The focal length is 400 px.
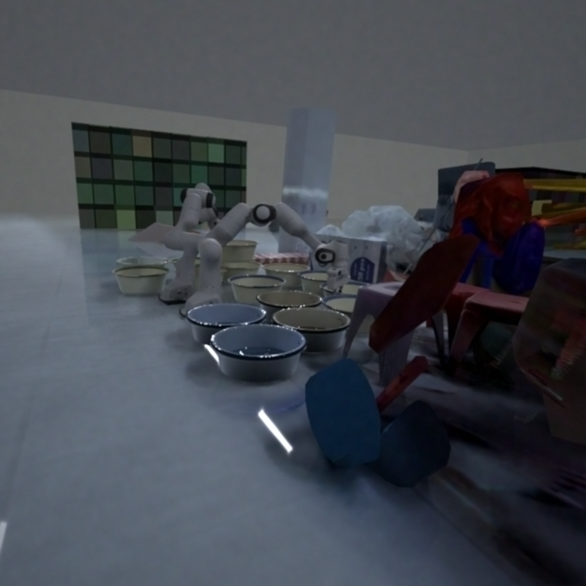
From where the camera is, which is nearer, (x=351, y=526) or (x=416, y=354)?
(x=351, y=526)

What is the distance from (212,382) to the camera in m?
1.361

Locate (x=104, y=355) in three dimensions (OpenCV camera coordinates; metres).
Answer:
(-0.737, 0.244, 1.556)

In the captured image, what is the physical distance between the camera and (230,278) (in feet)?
8.113

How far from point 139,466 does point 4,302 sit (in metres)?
1.840

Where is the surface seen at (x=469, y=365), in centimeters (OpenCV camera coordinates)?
(70.8, 29.2, 159.2)

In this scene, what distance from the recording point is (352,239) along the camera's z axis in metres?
3.193

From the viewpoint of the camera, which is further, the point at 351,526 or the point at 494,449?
the point at 494,449

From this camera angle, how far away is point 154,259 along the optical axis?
3.058 meters

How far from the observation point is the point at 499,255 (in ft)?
6.582

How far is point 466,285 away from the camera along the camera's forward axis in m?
1.795

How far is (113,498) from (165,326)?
1.150 m

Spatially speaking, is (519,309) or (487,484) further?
(519,309)

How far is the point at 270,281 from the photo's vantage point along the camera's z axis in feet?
8.508

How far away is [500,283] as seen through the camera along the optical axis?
1930 mm

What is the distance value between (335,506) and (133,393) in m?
0.751

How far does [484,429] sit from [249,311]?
3.646 feet
